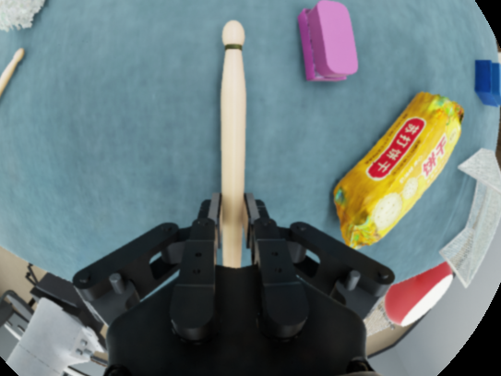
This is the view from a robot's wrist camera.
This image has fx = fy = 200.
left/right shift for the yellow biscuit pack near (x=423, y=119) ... 7.1 in right
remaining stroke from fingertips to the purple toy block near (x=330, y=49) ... 0.3 in
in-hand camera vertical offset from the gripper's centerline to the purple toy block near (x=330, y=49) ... 4.5 in up
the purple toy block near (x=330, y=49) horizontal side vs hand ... Right
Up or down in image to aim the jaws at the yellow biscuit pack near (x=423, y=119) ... Up
